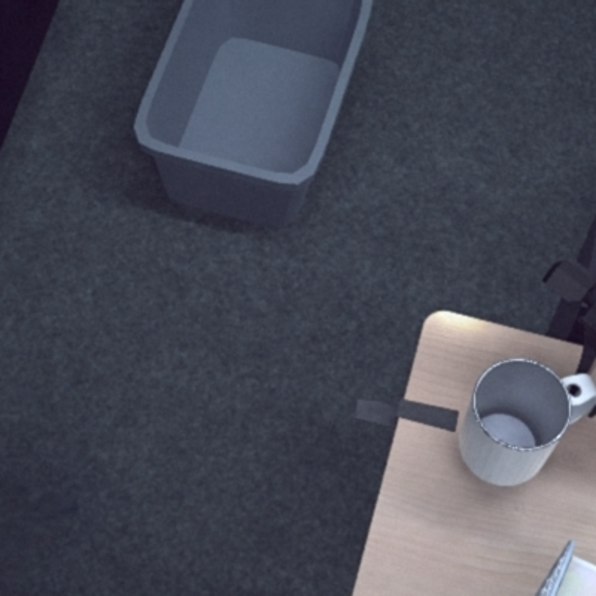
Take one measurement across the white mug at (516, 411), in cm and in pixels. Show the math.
Physical span ≈ 8.6 cm
Opposite edges: (478, 378), (555, 445)
Span in pixels = √((555 - 478)² + (445 - 378)²) = 102 px
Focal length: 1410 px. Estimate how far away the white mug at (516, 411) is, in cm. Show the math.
Distance = focal length · physical span / span in pixels = 1410 · 8.6 / 102 = 118.9 cm
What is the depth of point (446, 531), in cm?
127.1
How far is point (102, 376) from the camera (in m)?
2.052
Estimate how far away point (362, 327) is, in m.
2.114
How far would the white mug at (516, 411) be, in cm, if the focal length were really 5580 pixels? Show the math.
Distance = focal length · physical span / span in pixels = 5580 · 8.6 / 102 = 470.5 cm
